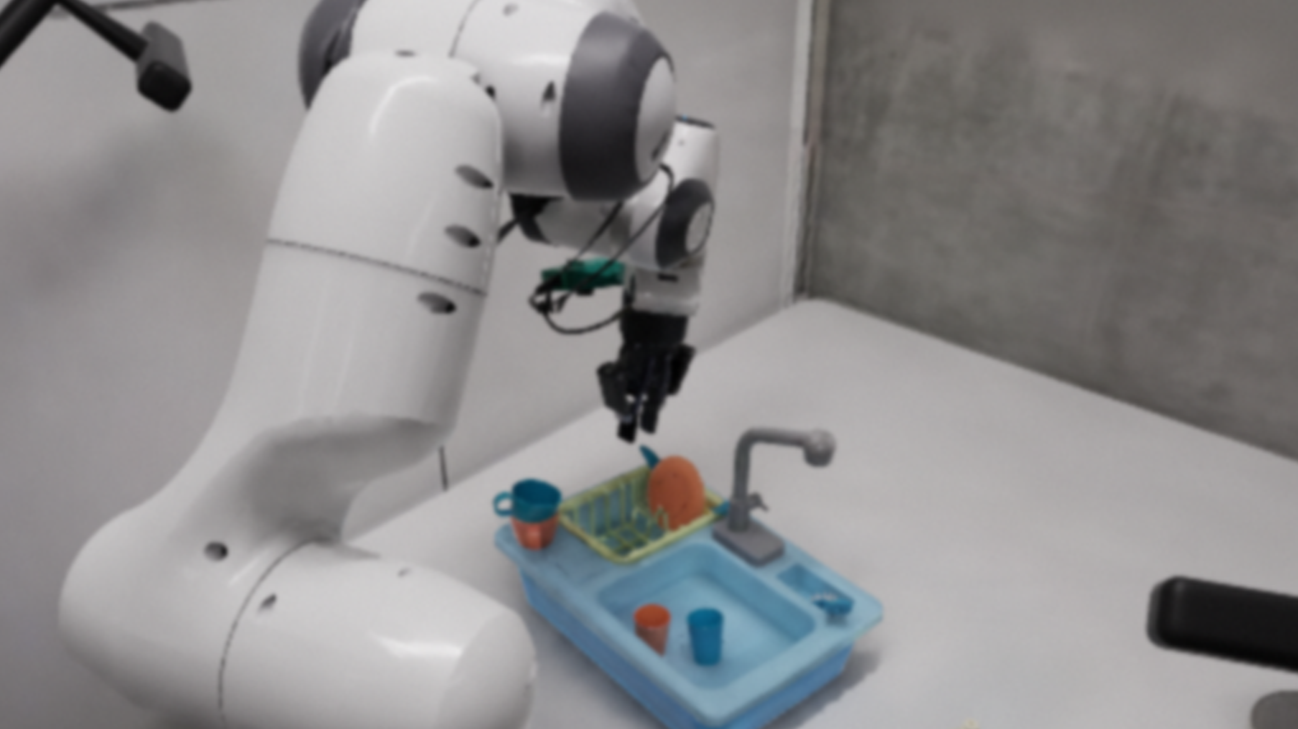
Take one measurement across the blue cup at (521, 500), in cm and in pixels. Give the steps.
True size ≈ 8.1 cm
Edge pixels: (492, 500), (560, 500)
Size in pixels = 560 - 492 = 68 px
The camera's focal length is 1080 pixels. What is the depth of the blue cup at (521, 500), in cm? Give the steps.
Distance = focal length * true size / size in pixels = 1080 * 8.1 / 68 = 128.6 cm
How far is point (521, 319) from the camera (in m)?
1.514
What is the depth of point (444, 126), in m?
0.507
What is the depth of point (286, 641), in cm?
49.3
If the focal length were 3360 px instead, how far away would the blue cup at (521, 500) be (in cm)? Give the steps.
Distance = focal length * true size / size in pixels = 3360 * 8.1 / 68 = 400.2 cm
